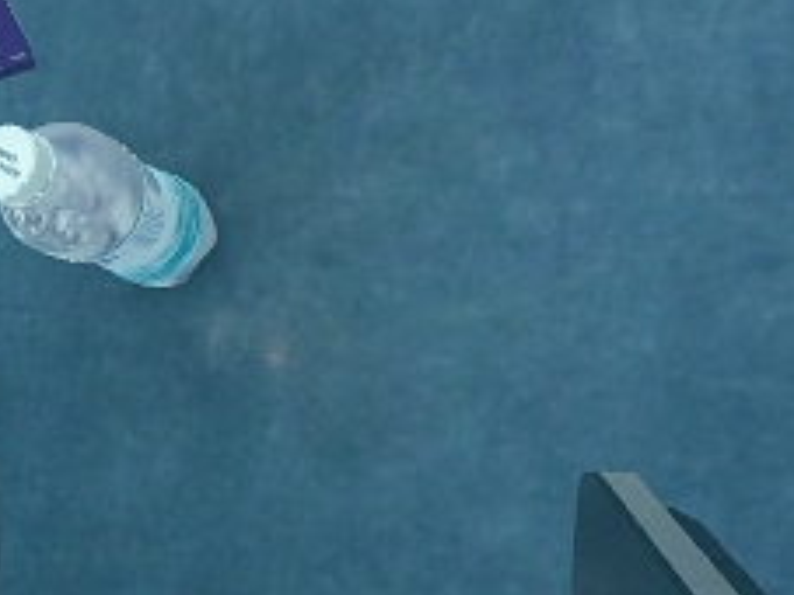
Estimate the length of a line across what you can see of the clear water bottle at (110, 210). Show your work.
Physical span ≈ 5.1 cm
Edge pixels: (85, 262), (136, 161)
Span in pixels = √((136 − 85)² + (262 − 161)²) = 113 px
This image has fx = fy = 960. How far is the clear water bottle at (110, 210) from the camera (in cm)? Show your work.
Depth = focal length × physical span ÷ span in pixels = 960 × 5.1 ÷ 113 = 43.3 cm
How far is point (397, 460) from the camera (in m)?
0.48
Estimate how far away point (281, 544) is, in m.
0.49
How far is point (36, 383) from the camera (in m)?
0.55
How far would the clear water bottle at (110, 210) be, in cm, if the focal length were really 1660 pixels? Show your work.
Depth = focal length × physical span ÷ span in pixels = 1660 × 5.1 ÷ 113 = 74.9 cm
